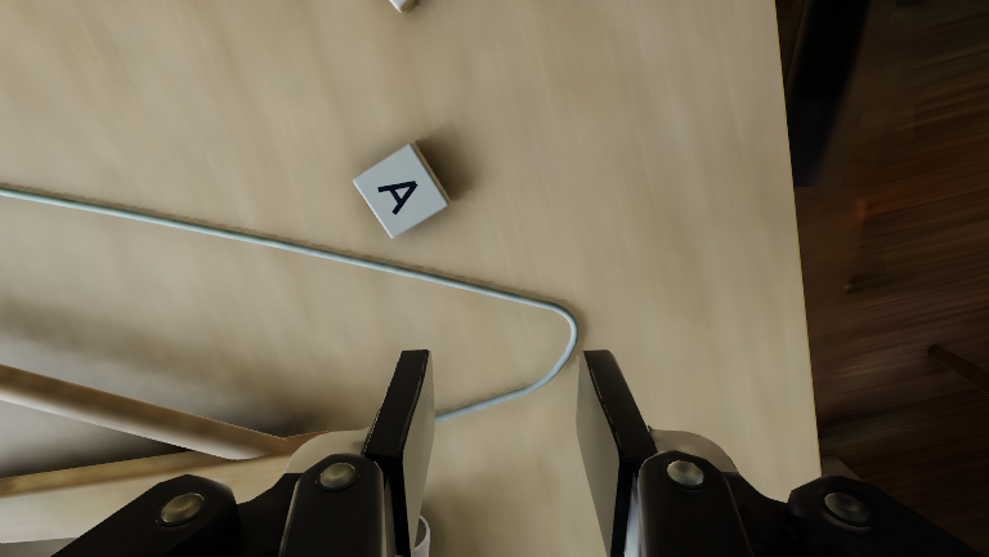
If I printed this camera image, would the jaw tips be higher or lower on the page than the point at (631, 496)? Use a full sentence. In the camera image, the jaw tips appear higher than the point at (631, 496).
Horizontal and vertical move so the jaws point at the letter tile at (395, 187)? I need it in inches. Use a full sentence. Lining the jaws up with the letter tile at (395, 187) requires a translation of 1.1 inches left and 1.6 inches up.
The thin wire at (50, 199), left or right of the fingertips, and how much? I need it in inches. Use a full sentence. Compared with the fingertips, the thin wire at (50, 199) sits off to the side by 5.0 inches left.
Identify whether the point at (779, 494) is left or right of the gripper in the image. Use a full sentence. From the hand's current position, the point at (779, 494) is to the right.
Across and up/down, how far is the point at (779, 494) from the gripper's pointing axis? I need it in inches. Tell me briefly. You'd move 3.7 inches right and 2.5 inches down.
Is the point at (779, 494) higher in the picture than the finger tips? No.
